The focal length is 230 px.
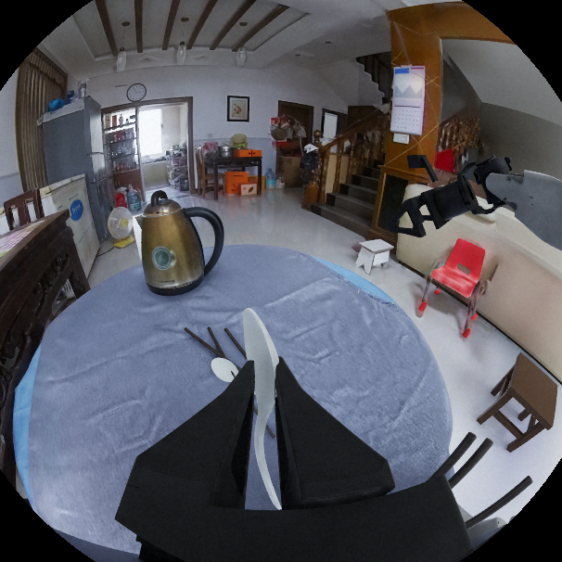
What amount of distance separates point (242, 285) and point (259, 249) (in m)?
0.209

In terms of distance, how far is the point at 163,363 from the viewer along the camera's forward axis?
35.4 cm

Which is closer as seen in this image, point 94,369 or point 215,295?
point 94,369

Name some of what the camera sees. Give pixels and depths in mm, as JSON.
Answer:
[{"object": "dark wooden stool", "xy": [517, 381], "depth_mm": 549}, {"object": "white spoon", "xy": [263, 345], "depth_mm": 111}, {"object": "gold electric kettle", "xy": [160, 256], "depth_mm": 464}]

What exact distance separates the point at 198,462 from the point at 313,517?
1.03 inches

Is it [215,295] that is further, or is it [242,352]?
[215,295]

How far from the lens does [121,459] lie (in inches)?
7.69

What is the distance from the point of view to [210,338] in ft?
1.367

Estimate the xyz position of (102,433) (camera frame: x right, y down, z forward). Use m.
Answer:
(-0.266, 0.230, 0.218)

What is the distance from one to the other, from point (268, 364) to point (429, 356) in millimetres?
427

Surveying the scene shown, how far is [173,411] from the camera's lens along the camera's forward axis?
0.281m

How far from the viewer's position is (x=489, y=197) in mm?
230

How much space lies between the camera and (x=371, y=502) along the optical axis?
27 millimetres

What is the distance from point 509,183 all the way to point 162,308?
676 millimetres

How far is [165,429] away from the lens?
0.830 ft

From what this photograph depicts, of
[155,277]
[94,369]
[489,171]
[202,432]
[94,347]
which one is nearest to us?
[202,432]

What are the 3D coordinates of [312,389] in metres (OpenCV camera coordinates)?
(0.049, 0.170, 0.336)

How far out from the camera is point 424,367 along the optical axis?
0.362m
